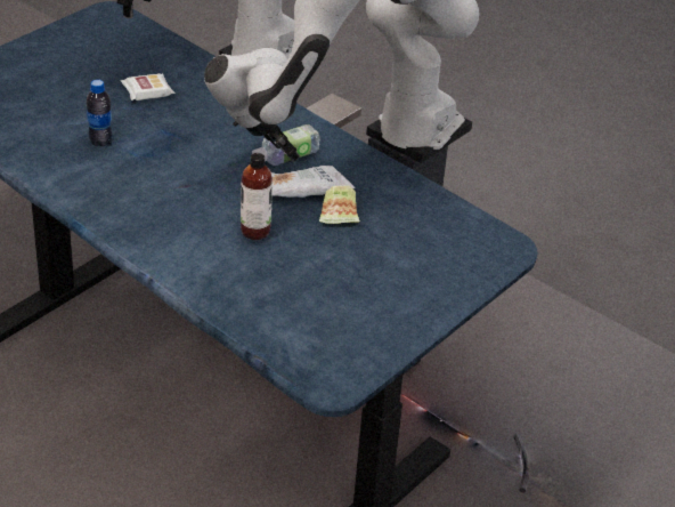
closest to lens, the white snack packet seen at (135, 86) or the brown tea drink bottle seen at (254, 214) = the brown tea drink bottle
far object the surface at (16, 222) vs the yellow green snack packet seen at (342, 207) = the surface at (16, 222)
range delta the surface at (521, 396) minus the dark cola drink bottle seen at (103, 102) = 0.57 m
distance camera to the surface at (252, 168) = 2.98 m
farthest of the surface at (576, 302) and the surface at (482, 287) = the surface at (576, 302)
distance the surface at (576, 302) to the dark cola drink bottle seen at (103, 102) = 1.61 m
